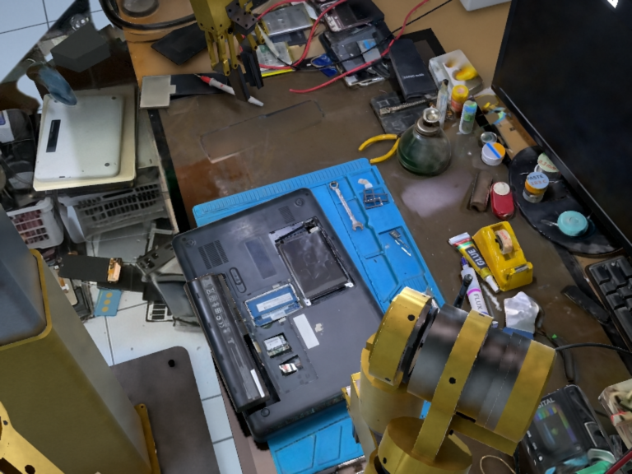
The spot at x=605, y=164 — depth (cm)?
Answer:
Somewhere near 101.5cm.
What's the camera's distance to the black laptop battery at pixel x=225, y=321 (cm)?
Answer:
Roughly 101.8cm from the viewpoint.
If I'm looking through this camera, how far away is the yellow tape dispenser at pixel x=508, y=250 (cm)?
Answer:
The camera is 109.3cm from the yellow tape dispenser at pixel x=508, y=250.
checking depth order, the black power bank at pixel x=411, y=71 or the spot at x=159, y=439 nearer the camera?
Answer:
Pretty sure it's the black power bank at pixel x=411, y=71.
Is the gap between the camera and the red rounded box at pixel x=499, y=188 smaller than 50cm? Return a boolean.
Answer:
false
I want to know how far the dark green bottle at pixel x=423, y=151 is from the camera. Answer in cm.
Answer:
Maybe 118.1cm.
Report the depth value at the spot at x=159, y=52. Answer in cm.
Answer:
138.8cm, roughly.
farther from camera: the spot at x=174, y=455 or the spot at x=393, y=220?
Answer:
The more distant is the spot at x=174, y=455.
